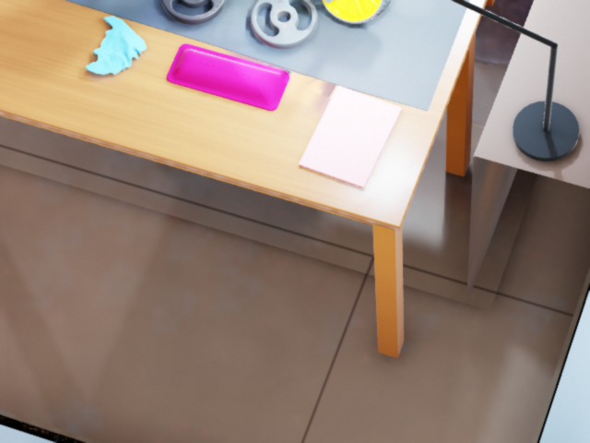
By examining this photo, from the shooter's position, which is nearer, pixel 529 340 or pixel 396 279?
pixel 396 279

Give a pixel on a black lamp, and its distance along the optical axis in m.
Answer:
(548, 134), 4.482 m

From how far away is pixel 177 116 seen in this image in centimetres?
454.7

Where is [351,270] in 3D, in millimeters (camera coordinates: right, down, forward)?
(138, 120, 5182)

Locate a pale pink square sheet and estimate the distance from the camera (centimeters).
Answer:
[347, 133], 449.9 centimeters

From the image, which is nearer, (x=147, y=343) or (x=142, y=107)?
(x=142, y=107)

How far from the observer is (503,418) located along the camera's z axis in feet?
16.341

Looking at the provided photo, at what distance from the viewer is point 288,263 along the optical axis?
5.200 m

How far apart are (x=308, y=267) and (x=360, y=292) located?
0.146m

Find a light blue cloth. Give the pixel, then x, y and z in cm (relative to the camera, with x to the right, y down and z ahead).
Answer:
[120,39], at (-38.1, -39.7, 463.5)

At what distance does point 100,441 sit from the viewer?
5.007 meters

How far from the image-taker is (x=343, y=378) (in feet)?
16.567

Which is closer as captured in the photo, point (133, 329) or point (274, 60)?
point (274, 60)

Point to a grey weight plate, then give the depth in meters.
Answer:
(286, 29), 4.608 meters

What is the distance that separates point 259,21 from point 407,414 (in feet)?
3.332

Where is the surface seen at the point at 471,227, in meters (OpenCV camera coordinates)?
(0.398, 0.014, 4.797)

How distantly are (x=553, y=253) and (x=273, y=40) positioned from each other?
1.006 m

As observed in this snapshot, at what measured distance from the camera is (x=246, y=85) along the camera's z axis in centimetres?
454.3

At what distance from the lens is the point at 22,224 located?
17.354 feet

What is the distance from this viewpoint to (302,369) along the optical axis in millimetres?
5066

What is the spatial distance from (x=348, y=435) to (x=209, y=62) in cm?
98.7
